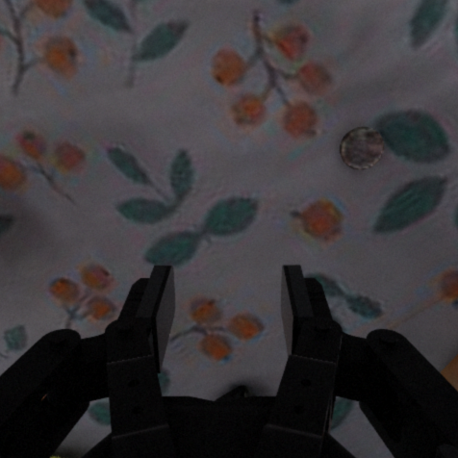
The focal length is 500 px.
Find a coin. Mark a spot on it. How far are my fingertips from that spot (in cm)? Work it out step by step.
Where the fingertips would meet: at (227, 292), depth ≈ 19.1 cm
Coin: at (357, 151), depth ≈ 28.4 cm
Forward = object depth - fingertip depth = 28.4 - 19.1 = 9.3 cm
Right of the fingertips ≈ 7.2 cm
Down from the fingertips ≈ -6.4 cm
Straight-line distance = √(forward² + right² + down²) = √(9.3² + 7.2² + (-6.4)²) = 13.4 cm
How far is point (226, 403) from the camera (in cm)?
12.4
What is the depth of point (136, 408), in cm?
11.4
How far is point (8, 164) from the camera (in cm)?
29.5
